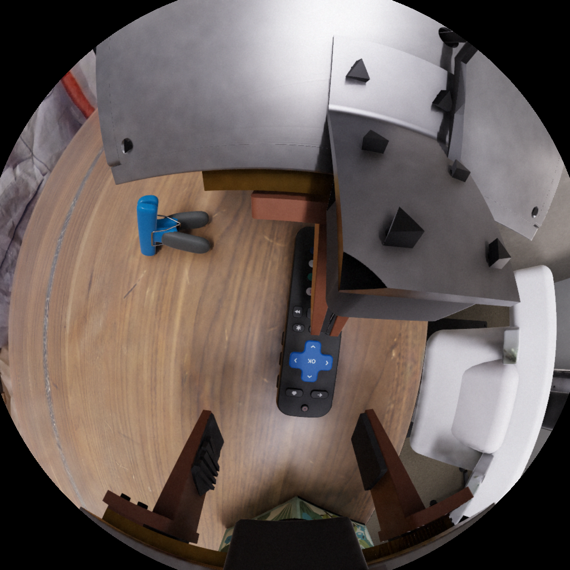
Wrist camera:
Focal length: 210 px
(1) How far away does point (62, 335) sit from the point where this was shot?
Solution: 154mm.
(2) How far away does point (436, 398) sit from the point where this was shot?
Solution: 321mm.
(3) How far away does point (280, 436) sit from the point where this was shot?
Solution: 140mm.
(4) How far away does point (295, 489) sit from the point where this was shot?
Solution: 128mm.
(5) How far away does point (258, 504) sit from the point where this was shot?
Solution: 124mm.
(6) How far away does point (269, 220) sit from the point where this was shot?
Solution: 173mm.
